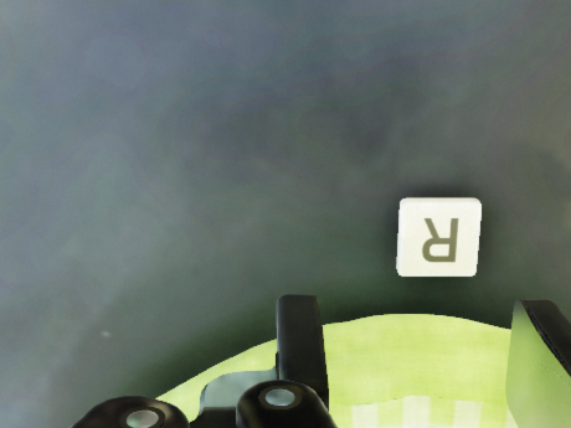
<question>Estimate depth: point <206, 315>. In centimetres, please.</question>
<answer>22.7</answer>
<question>What's the camera's distance to the white tile located at <425, 238> (centimetres)?</question>
<answer>21.6</answer>
<question>What depth would a depth sensor at the camera report for point <380, 122> (centimetres)?</question>
<answer>21.2</answer>
<question>Please report the distance between the lens and point <248, 354>. In centimetres, please.</question>
<answer>21.2</answer>
<question>Estimate how far from the lens point <68, 191> is. In centimetres, please.</question>
<answer>21.6</answer>
<question>How far away from the viewer does point <350, 372> sit (centimetres)?</question>
<answer>19.7</answer>
<question>From the camera, how far is point <535, 189> (centimetres)?</question>
<answer>21.8</answer>
<question>Find the distance between point <332, 102> and the camera. In centimetres, please.</question>
<answer>21.1</answer>
